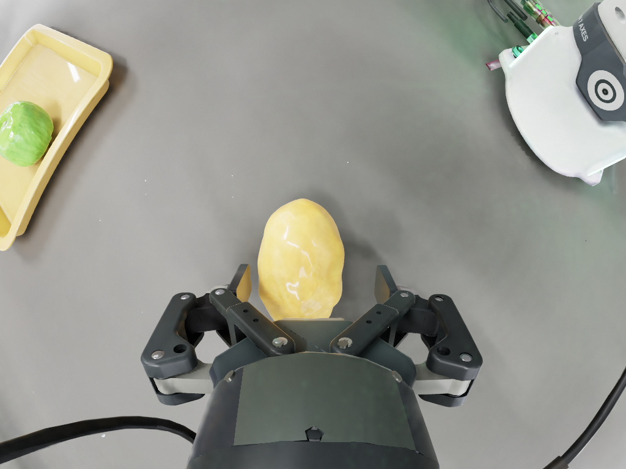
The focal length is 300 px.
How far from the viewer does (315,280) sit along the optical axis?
0.180 m

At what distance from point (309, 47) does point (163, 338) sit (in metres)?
0.296

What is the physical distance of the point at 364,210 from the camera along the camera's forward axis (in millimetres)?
253

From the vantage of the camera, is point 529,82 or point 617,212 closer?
point 529,82

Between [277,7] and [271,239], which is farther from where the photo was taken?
[277,7]

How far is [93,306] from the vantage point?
0.240 metres

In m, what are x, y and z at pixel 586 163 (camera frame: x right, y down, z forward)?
(0.277, -0.072, 0.208)

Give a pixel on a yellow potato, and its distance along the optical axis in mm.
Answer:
(294, 282), 178 mm

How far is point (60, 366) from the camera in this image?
23.0 centimetres

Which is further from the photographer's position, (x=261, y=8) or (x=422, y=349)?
(x=261, y=8)

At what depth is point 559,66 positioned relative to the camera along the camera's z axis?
6.70 inches

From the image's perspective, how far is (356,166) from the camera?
0.257 metres

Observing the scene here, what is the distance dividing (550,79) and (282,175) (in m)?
0.266

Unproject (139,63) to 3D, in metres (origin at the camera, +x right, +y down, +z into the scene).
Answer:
(-0.205, -0.202, 0.272)

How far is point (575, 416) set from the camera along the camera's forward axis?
22.6 centimetres

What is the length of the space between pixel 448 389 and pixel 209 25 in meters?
0.397

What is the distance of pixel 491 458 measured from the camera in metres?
0.223

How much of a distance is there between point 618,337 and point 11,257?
2.649 feet

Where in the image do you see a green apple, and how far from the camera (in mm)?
(20,117), 195 mm
